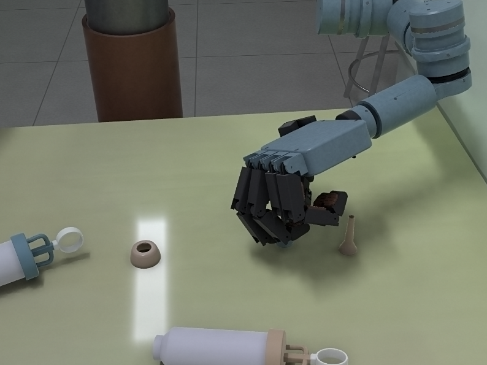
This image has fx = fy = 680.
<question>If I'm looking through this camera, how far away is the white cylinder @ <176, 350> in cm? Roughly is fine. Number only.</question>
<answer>67</answer>
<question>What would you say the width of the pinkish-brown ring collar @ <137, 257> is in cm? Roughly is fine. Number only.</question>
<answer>4</answer>
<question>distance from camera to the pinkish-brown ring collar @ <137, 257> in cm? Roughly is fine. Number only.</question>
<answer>81</answer>
